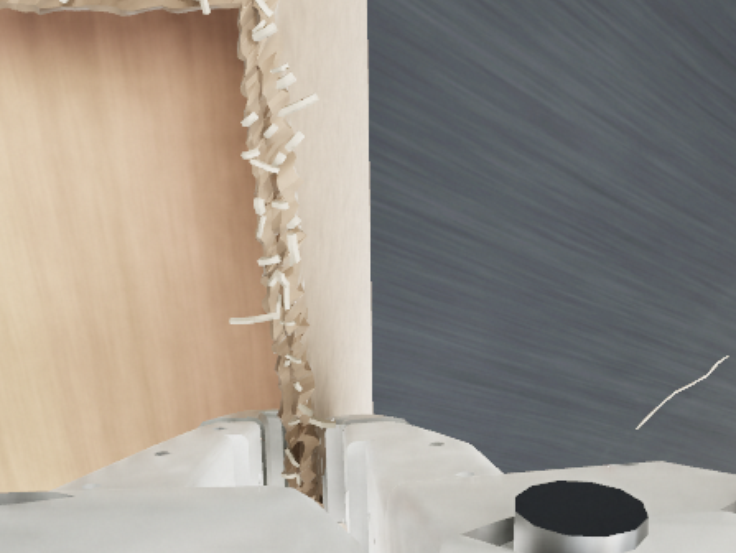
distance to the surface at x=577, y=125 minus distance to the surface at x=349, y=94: 8 inches
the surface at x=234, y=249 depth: 5 inches
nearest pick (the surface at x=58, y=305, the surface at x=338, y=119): the surface at x=338, y=119
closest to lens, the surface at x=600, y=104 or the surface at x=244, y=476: the surface at x=244, y=476
